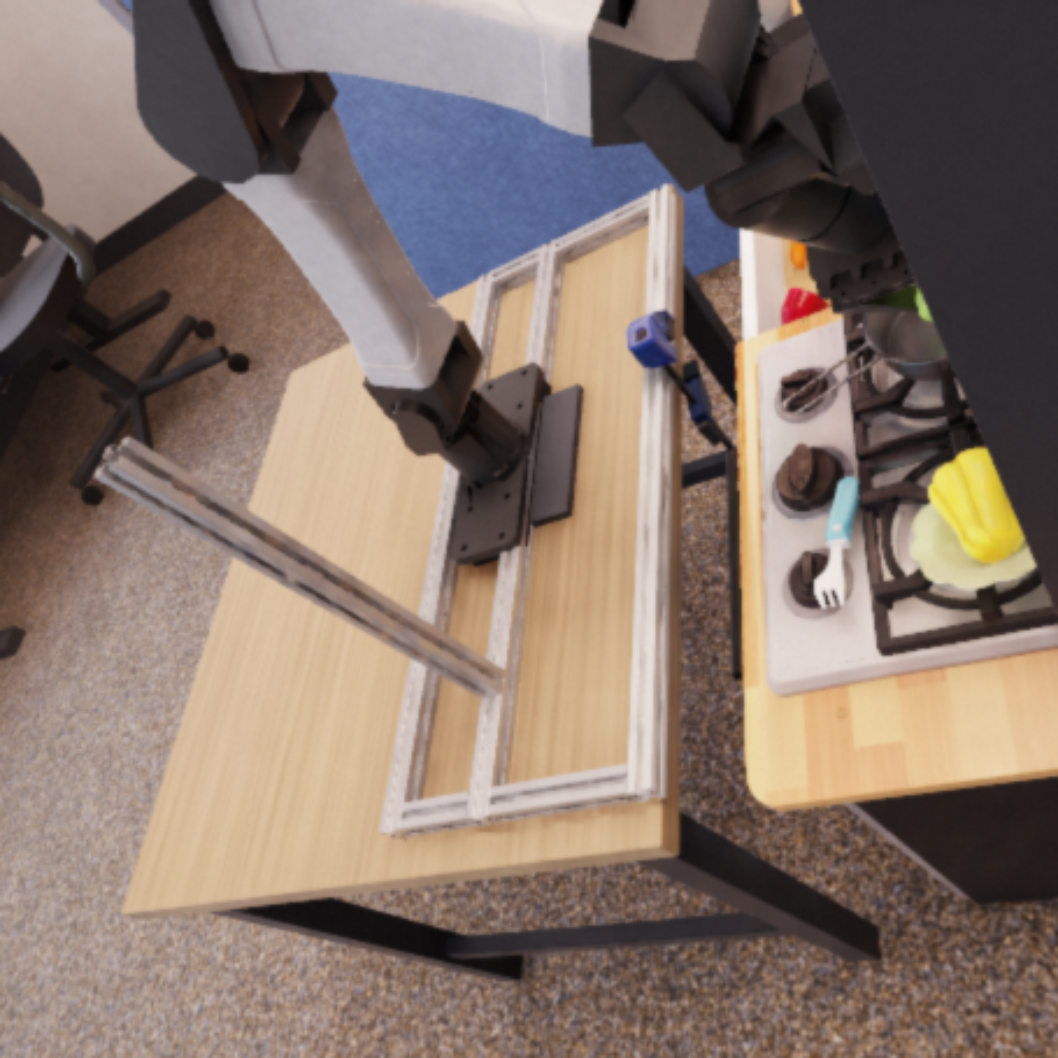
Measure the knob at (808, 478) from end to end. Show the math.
True size ≈ 4.7 cm
Opposite edges: (793, 509), (823, 449)
Size in the image = √((823 − 793)² + (509 − 449)²) = 67 px
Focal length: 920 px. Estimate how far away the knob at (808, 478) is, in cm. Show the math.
Depth = focal length × true size ÷ size in the image = 920 × 4.7 ÷ 67 = 64.5 cm
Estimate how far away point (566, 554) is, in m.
0.745
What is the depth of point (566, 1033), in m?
1.119
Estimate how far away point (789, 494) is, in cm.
62.1
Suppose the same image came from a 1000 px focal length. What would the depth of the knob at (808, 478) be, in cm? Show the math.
Depth = focal length × true size ÷ size in the image = 1000 × 4.7 ÷ 67 = 70.1 cm
